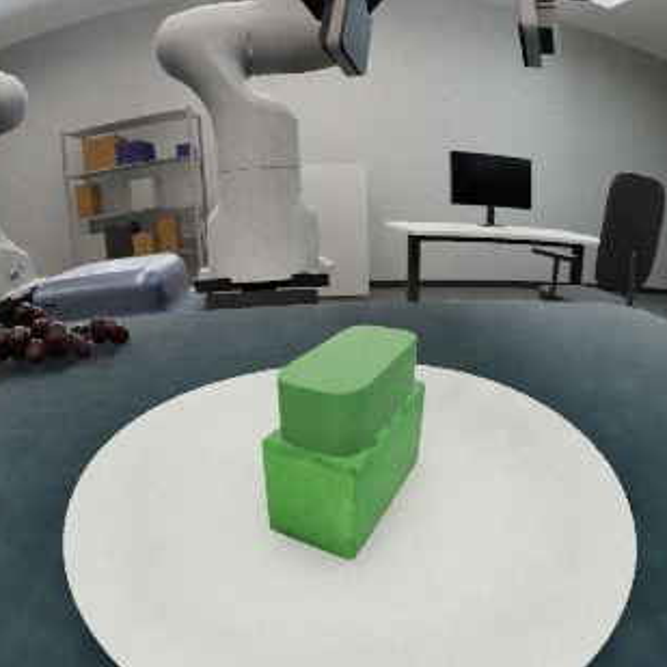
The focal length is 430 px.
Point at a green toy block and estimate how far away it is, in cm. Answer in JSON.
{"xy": [329, 406], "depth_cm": 11.3}
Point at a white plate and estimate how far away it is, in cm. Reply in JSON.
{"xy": [301, 644], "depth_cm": 9.8}
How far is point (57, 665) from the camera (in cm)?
9.2
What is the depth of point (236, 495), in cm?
16.1
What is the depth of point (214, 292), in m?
0.536
